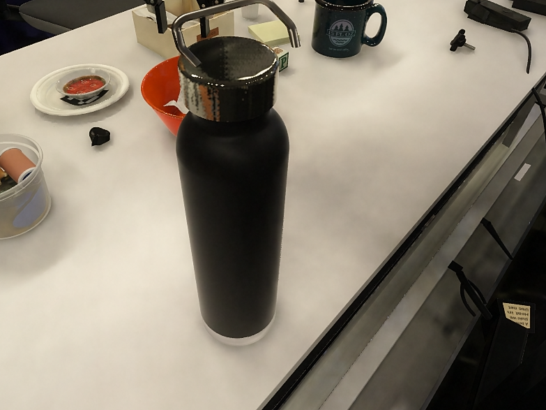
The depth of the dark mug at column 332, row 22 is 74.3 cm.
The depth of the black water bottle at column 227, row 275 is 31.5 cm.
The depth of the spot at pixel column 103, row 254 is 46.3 cm.
The depth of the spot at pixel column 273, row 395 is 39.4 cm.
The depth of the spot at pixel column 81, row 374 is 37.3 cm.
